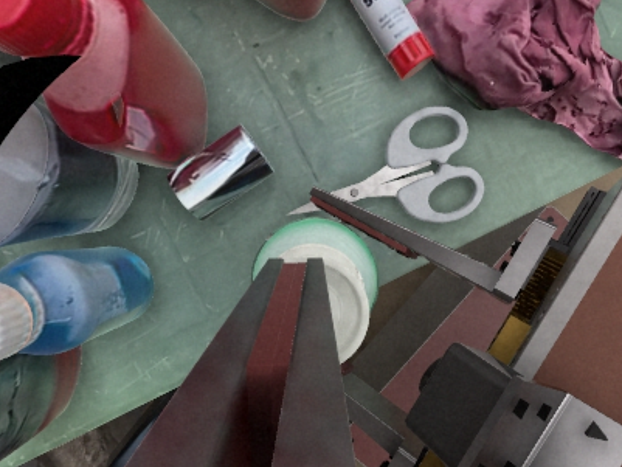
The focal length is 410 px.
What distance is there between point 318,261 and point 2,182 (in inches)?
5.52

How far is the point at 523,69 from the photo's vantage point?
0.230 meters

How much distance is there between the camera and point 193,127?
0.245 m

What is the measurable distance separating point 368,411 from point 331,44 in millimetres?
231

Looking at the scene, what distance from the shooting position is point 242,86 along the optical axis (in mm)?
275

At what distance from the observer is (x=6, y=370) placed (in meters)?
0.218

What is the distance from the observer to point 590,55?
0.237 m

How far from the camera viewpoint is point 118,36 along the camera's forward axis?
161 mm

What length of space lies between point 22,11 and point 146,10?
2.99 inches

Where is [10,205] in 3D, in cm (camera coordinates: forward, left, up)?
(16.8, 12.0, 1.1)

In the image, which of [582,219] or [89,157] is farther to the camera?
[89,157]

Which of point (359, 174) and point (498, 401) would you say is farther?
point (359, 174)

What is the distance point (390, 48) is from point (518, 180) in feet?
0.401

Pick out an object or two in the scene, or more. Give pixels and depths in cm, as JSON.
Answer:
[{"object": "small blue bottle", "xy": [79, 290], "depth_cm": 20.4}, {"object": "scissors", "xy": [414, 157], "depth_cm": 26.5}]

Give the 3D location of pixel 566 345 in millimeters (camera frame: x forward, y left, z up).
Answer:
(103, -68, -30)

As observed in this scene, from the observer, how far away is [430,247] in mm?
133

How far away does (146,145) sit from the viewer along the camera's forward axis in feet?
0.654

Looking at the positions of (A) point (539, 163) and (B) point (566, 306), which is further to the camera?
(A) point (539, 163)
